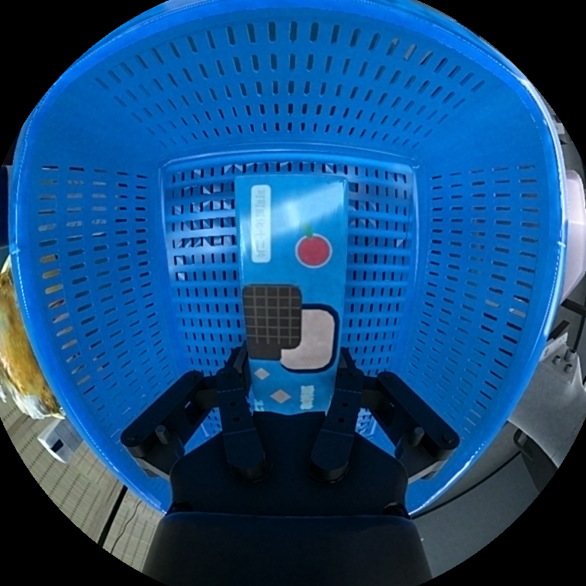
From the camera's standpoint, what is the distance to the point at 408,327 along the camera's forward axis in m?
0.158

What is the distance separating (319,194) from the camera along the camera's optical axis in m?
0.089

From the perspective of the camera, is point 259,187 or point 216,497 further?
point 259,187

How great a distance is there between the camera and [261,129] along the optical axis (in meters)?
0.106

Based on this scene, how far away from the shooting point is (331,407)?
78 mm

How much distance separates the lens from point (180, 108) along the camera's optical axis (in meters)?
0.075

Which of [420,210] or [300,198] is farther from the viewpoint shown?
[420,210]

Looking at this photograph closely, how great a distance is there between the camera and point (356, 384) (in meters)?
0.099

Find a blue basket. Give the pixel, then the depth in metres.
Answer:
[488,146], 0.067 metres

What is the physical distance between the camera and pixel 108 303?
3.90 inches

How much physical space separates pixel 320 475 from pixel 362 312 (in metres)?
0.122

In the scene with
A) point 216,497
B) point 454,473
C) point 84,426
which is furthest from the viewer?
point 454,473

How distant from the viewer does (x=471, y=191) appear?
9.0 centimetres

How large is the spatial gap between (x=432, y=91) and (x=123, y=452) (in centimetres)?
28.0

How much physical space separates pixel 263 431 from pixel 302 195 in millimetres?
99

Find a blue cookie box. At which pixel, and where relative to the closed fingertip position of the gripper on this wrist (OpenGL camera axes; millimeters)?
(301, 214), offset (5, 78, 58)

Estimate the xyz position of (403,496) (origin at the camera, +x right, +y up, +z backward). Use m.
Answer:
(0.035, -0.064, -0.041)

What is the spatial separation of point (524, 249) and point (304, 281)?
0.117 meters

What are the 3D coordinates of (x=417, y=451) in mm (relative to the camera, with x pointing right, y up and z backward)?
(50, -63, -61)
